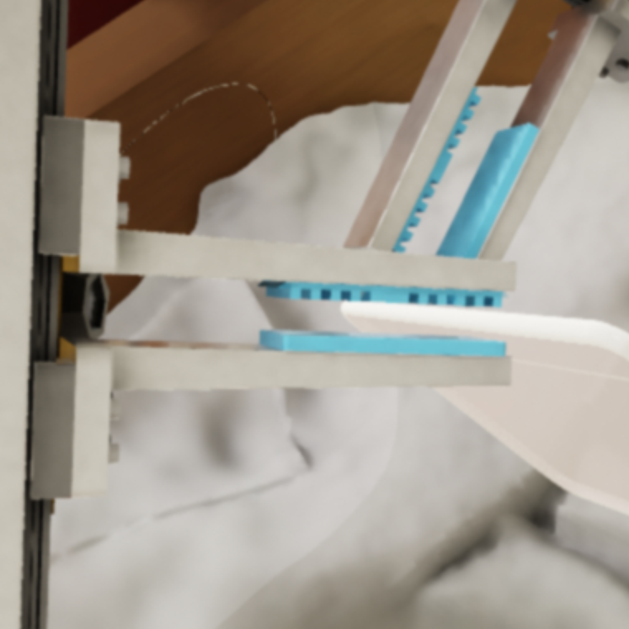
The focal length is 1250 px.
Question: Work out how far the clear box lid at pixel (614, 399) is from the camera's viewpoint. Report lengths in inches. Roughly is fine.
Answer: Roughly 9 inches

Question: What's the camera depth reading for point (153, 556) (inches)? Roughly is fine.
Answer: Roughly 17 inches

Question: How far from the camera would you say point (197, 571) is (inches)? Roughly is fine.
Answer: Roughly 17 inches

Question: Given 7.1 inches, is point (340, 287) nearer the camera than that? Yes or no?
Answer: No

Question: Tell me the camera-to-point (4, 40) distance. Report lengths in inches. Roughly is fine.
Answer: Roughly 8 inches

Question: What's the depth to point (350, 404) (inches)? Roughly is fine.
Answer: Roughly 19 inches

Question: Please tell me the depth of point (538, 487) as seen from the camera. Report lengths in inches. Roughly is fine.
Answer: Roughly 18 inches

